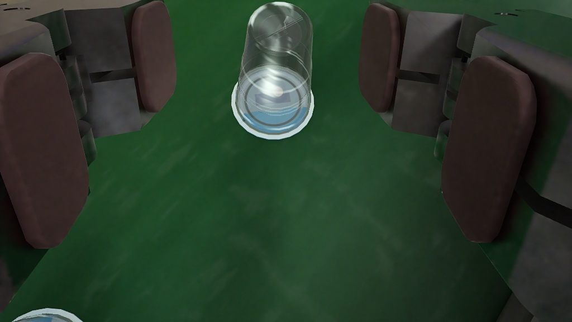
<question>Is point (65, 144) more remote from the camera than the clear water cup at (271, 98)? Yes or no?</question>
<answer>no</answer>
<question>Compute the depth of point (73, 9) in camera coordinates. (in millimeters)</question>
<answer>94 millimeters</answer>
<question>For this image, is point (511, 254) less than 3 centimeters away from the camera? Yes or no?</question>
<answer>no</answer>
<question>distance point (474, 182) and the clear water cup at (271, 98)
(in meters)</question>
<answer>0.195 meters</answer>
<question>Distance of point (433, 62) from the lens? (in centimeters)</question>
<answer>10.5 centimeters</answer>
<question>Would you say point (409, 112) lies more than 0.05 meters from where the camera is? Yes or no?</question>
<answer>yes</answer>
